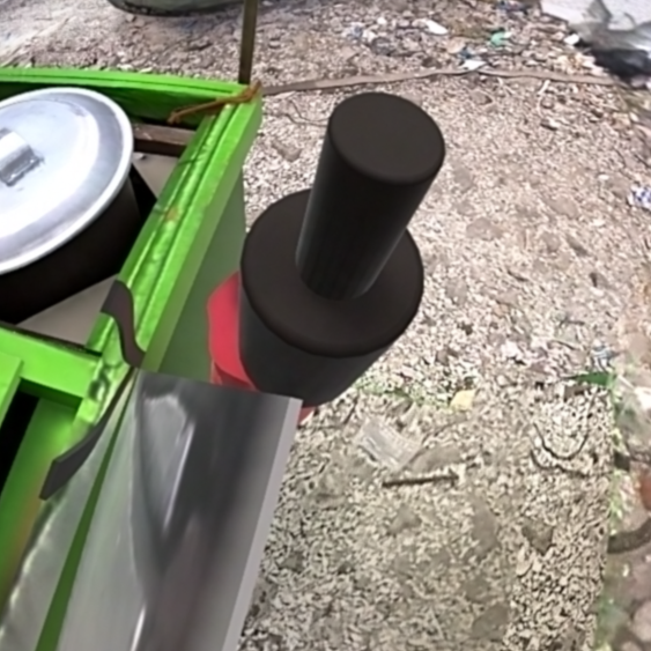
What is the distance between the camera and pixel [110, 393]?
34.7 centimetres
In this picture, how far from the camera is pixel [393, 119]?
9.5 centimetres
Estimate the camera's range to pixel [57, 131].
43.2 centimetres
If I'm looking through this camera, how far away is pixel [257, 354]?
17.2 centimetres
